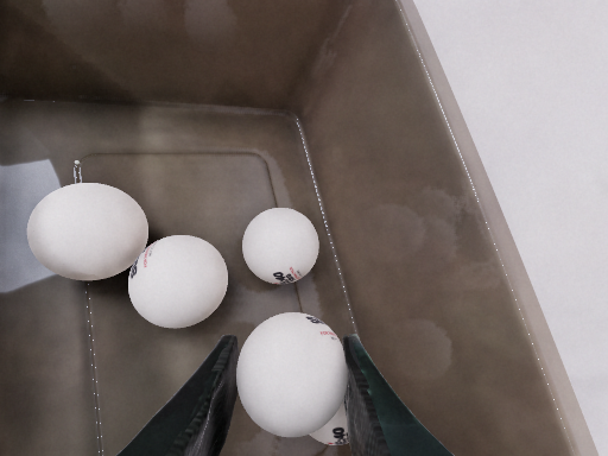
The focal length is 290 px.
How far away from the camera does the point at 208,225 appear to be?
160mm

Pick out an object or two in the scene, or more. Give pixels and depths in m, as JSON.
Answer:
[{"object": "white table tennis ball", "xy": [272, 378], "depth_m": 0.088}]

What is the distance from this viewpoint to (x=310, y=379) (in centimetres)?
8.8

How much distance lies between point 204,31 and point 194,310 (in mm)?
135

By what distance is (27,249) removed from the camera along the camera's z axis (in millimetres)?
126

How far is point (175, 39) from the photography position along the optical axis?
14.4 centimetres

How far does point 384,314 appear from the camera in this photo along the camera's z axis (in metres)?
0.162

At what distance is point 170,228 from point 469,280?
0.146 metres

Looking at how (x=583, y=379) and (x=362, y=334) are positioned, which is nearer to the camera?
(x=362, y=334)

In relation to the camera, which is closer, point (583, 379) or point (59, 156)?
point (59, 156)

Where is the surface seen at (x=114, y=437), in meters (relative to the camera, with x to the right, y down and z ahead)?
(-0.078, 0.086, 0.119)

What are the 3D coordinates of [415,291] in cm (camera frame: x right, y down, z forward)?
(5.6, 3.2, 14.6)

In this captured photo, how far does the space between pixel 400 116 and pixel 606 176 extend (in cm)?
15.5

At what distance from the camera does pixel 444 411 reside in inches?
5.42

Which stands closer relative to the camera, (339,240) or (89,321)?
(89,321)

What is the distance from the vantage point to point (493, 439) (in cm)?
12.2

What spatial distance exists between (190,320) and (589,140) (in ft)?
0.876

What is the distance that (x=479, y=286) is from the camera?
0.403 feet
